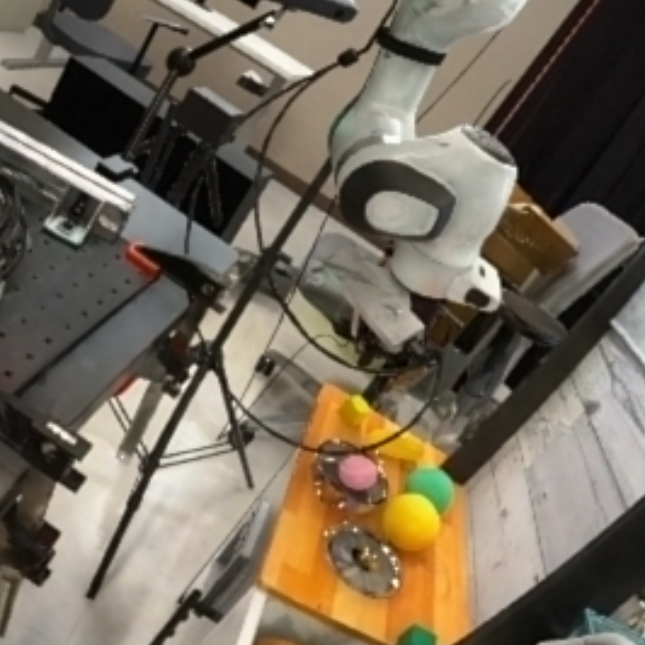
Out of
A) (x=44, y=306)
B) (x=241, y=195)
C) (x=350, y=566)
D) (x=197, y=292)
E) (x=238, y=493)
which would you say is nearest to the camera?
(x=44, y=306)

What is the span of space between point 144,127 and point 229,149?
123.4cm

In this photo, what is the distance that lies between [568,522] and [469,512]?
0.733 ft

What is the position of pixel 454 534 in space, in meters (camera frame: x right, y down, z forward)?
(0.167, 0.277, 0.729)

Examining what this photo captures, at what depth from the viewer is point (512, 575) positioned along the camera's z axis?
1.927 ft

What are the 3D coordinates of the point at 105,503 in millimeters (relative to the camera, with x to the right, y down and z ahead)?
(-456, 376, 1154)

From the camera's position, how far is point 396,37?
1.781 feet

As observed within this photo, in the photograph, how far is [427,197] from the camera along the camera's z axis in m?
0.538

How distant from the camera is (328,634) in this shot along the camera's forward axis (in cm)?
52.8

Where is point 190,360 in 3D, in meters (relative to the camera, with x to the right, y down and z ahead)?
(-0.127, 0.036, 0.564)

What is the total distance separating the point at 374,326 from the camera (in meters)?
0.599

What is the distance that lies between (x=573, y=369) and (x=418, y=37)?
468mm

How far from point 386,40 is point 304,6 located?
16.2cm

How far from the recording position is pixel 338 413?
2.676 ft

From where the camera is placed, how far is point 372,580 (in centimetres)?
58.0

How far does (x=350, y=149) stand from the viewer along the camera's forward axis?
1.870ft

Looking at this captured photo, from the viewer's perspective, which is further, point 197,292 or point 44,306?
point 197,292

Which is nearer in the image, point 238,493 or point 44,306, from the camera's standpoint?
point 44,306

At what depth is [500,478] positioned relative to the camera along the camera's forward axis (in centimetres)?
74.9

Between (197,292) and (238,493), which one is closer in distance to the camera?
(197,292)

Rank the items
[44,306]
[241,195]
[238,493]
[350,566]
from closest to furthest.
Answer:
[44,306] < [350,566] < [238,493] < [241,195]

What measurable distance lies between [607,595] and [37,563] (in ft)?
1.526

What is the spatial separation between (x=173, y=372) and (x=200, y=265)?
10.8 centimetres
